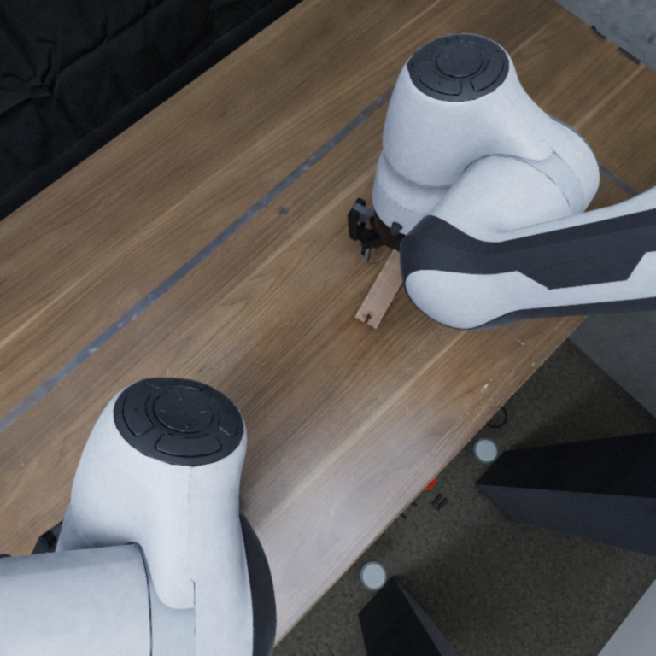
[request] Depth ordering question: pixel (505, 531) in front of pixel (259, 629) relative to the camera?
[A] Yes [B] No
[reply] B
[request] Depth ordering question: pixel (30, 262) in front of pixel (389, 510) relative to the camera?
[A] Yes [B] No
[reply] B
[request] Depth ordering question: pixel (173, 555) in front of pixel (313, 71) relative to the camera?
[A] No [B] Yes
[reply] B
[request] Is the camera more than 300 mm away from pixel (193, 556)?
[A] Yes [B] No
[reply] B
